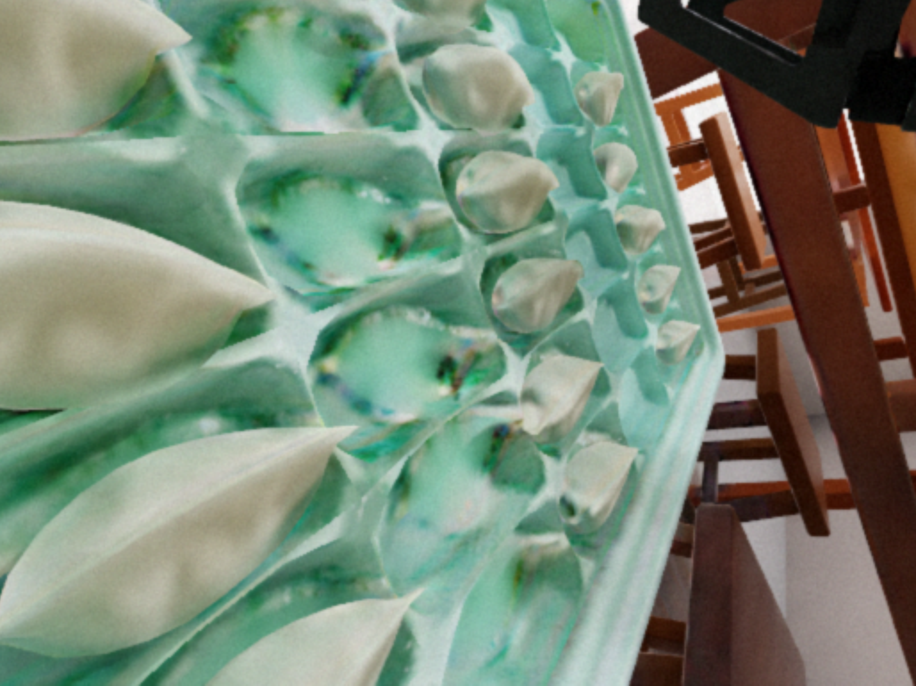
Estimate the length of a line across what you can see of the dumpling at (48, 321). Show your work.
Physical size ≈ 2.5 cm
Opposite edges: (40, 409), (60, 208)
Size in pixels = √((60 − 40)² + (409 − 208)²) = 202 px
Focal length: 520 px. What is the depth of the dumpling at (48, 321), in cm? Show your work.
Distance = focal length × physical size / size in pixels = 520 × 2.5 / 202 = 6.4 cm
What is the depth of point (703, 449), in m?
1.393
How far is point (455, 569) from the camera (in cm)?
12.5
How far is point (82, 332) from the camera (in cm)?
6.4
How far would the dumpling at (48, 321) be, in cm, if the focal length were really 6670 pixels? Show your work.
Distance = focal length × physical size / size in pixels = 6670 × 2.5 / 202 = 82.5 cm
